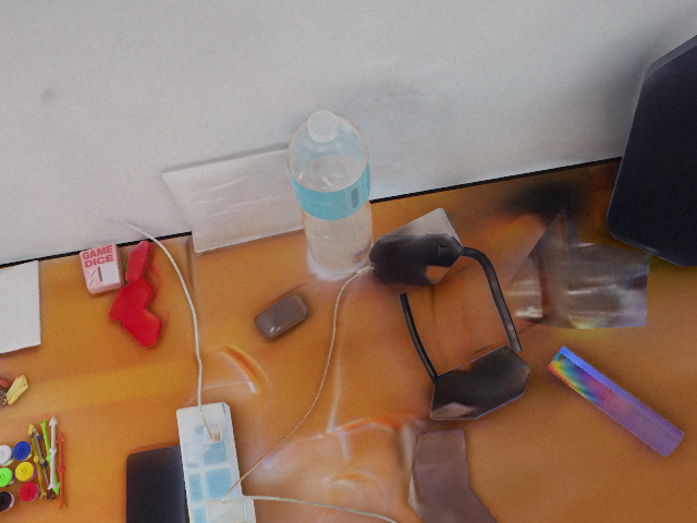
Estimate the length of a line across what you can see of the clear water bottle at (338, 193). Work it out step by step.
Real size ~ 8.7 cm
Edges: (297, 199), (370, 190)
Size in the image = sqrt((370 - 297)**2 + (199 - 190)**2) = 74 px
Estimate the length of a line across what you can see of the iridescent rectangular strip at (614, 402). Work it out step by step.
Real size ~ 3.8 cm
Edges: (606, 413), (625, 389)
Size in the image = sqrt((625 - 606)**2 + (413 - 389)**2) = 31 px
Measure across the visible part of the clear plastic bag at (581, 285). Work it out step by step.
Real size ~ 18.0 cm
Edges: (528, 254), (645, 323)
Size in the image = sqrt((645 - 528)**2 + (323 - 254)**2) = 136 px
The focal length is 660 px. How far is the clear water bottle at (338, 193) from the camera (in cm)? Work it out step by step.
Depth = focal length * real size / size in the image = 660 * 8.7 / 74 = 77.6 cm
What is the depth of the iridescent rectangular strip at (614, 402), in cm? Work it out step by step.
Depth = focal length * real size / size in the image = 660 * 3.8 / 31 = 80.9 cm
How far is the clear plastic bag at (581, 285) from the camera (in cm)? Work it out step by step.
Depth = focal length * real size / size in the image = 660 * 18.0 / 136 = 87.4 cm
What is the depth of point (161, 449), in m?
0.860
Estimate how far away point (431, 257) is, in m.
0.870
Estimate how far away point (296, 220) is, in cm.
96.6
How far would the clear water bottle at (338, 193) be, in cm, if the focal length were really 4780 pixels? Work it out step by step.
Depth = focal length * real size / size in the image = 4780 * 8.7 / 74 = 562.0 cm
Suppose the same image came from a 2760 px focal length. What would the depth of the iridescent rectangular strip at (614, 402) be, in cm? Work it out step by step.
Depth = focal length * real size / size in the image = 2760 * 3.8 / 31 = 338.3 cm
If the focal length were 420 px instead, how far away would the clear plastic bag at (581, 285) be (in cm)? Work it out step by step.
Depth = focal length * real size / size in the image = 420 * 18.0 / 136 = 55.6 cm
